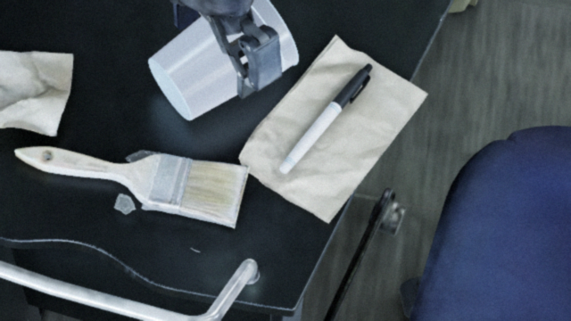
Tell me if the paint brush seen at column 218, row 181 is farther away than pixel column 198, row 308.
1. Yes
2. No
2. No
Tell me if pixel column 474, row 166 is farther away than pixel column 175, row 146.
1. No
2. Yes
2. Yes
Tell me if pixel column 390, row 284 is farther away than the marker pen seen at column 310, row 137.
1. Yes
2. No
1. Yes
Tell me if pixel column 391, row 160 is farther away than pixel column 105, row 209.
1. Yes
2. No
1. Yes
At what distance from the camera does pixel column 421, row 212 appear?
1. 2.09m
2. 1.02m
1. 2.09m
